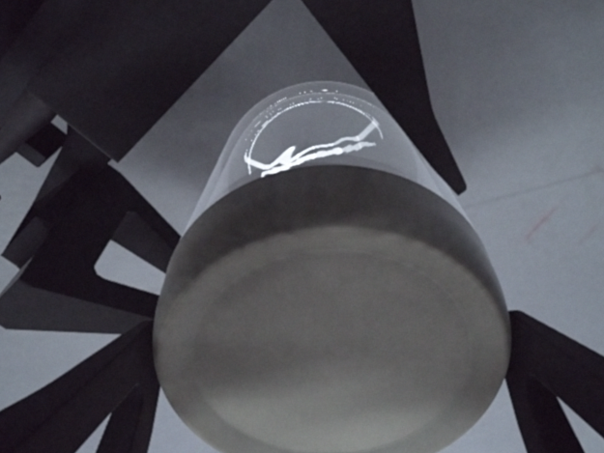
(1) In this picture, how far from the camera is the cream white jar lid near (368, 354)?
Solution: 10.6 cm.
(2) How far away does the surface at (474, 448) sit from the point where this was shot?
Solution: 28.7 cm.
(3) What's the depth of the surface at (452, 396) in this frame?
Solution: 11.2 cm.
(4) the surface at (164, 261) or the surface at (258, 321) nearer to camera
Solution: The surface at (258, 321).
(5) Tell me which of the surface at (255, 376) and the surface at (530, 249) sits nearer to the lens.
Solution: The surface at (255, 376).
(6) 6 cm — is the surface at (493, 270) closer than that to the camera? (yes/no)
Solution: No.
